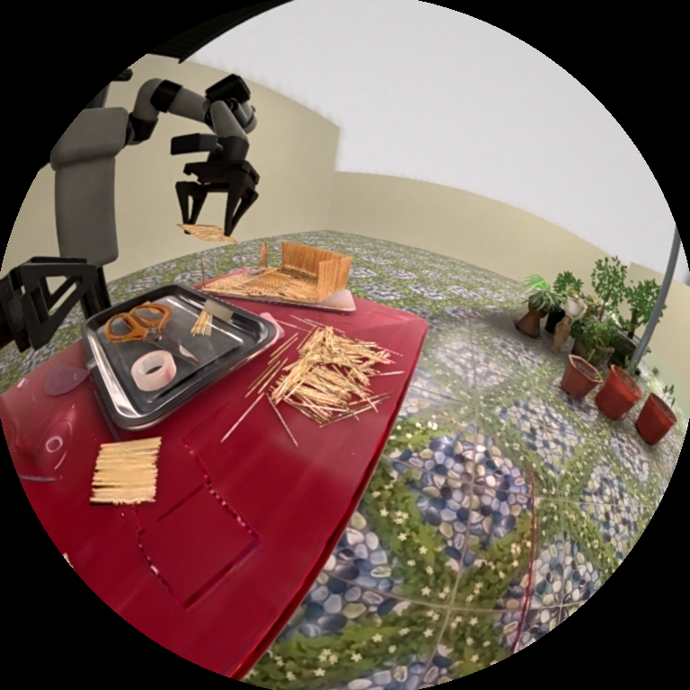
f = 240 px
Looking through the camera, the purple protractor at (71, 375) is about 0.16 m away.
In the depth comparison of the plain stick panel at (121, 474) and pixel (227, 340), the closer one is the plain stick panel at (121, 474).
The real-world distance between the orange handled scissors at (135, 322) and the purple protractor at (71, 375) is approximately 0.12 m.
